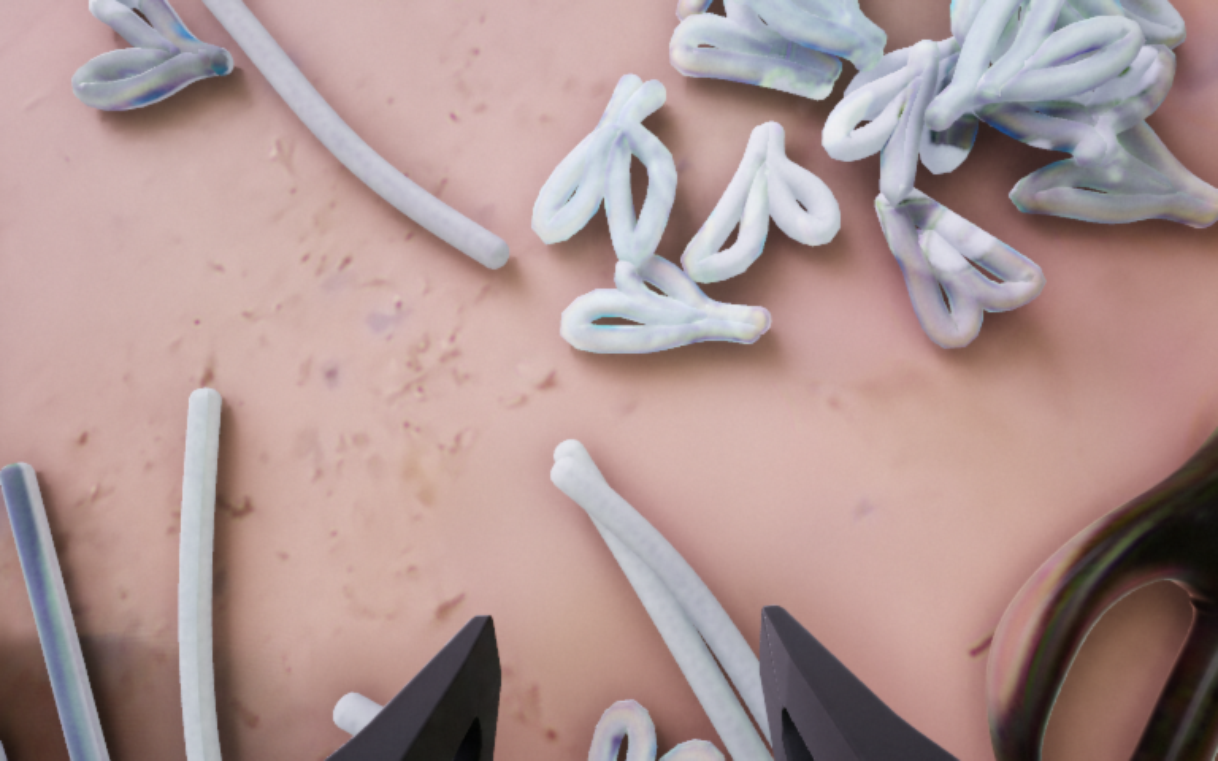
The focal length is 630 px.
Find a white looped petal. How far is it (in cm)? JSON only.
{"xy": [670, 311], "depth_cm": 14.1}
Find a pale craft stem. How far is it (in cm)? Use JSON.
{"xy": [38, 543], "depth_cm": 14.5}
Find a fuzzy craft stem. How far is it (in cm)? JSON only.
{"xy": [405, 192], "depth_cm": 14.5}
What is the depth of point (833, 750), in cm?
7.0
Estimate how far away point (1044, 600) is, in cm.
13.1
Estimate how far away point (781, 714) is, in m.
0.092
